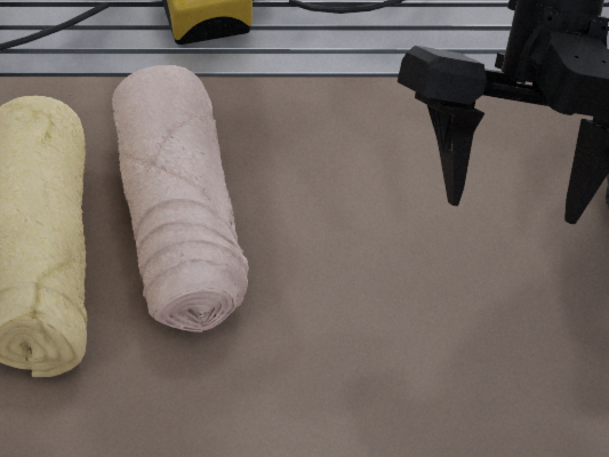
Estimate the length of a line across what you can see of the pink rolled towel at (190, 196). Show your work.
True span ≈ 7.4 cm
Endpoints: (129, 208), (227, 189)
Span in the image = √((227 − 129)² + (208 − 189)²) = 100 px
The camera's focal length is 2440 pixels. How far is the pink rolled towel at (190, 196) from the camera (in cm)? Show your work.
Distance from the camera = focal length × true span / span in the image = 2440 × 7.4 / 100 = 180.6 cm
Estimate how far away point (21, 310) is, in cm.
171.6
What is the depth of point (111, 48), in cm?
219.0
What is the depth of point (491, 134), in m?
1.92
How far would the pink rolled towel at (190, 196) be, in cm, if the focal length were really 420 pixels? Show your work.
Distance from the camera = focal length × true span / span in the image = 420 × 7.4 / 100 = 31.1 cm
